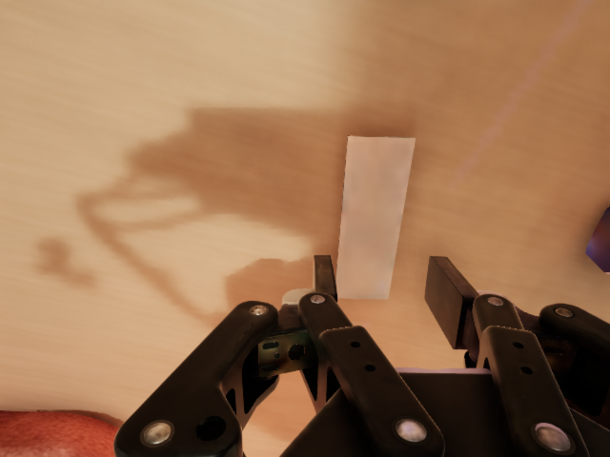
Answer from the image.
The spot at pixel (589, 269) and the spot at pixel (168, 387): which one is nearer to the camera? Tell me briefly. It looks like the spot at pixel (168, 387) is nearer.
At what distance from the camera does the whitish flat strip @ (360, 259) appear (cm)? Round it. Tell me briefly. Looks like 19 centimetres.
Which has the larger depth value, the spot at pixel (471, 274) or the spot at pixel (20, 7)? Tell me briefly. The spot at pixel (471, 274).
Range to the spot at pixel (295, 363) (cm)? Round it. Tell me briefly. Somewhere near 12 centimetres.
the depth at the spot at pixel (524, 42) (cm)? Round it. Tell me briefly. It's 14 centimetres away.
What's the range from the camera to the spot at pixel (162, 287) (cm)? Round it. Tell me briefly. It's about 20 centimetres away.
